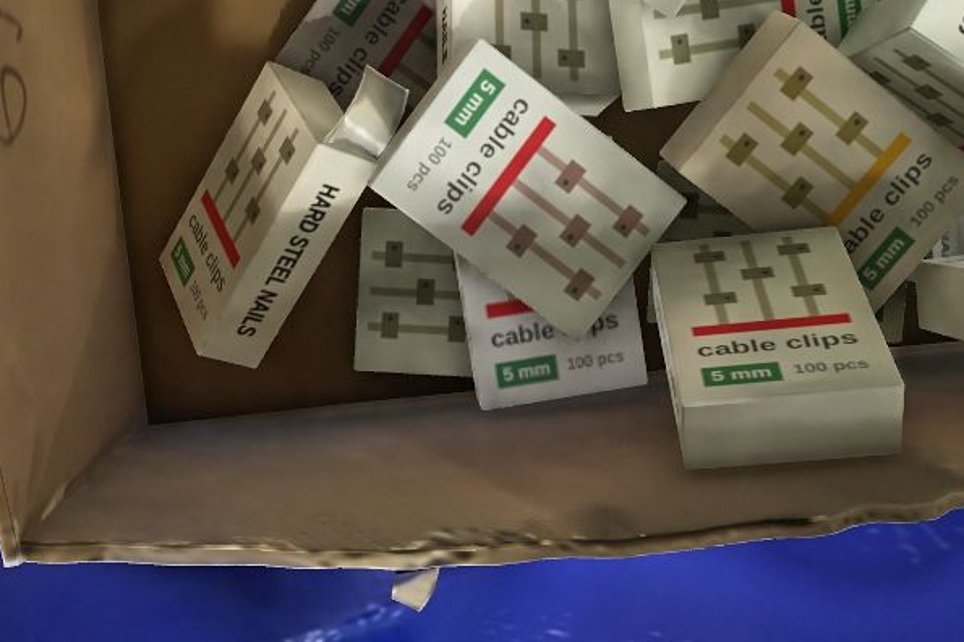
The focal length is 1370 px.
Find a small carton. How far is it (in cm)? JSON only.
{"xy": [517, 143], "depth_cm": 46.3}
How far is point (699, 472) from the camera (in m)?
0.410
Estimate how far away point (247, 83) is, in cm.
54.3
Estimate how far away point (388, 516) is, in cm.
39.6
